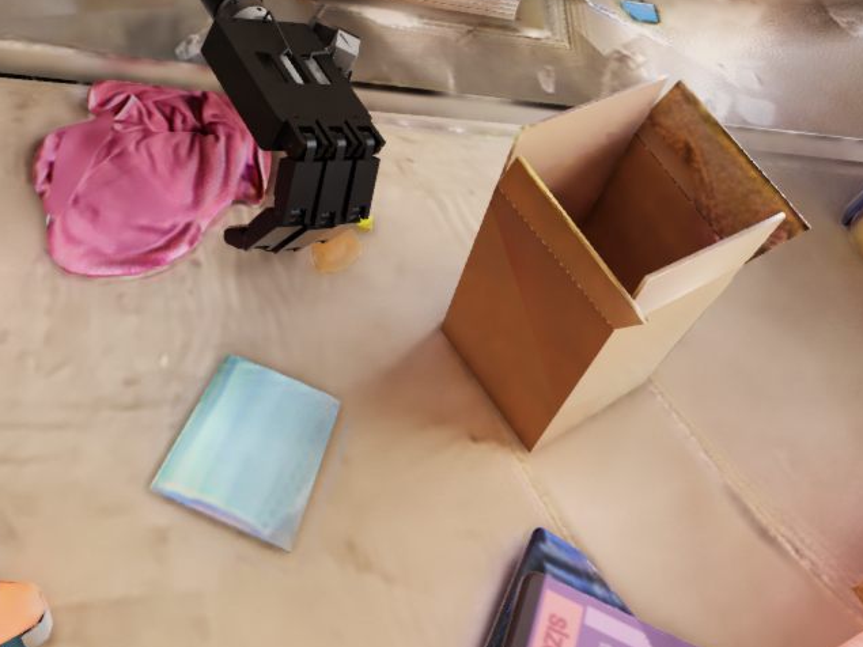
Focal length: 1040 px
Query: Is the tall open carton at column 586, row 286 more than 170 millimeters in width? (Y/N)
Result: Y
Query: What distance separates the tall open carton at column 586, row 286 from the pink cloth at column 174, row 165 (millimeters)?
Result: It's about 440 millimeters.
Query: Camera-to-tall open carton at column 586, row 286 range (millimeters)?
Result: About 771 millimeters from the camera.
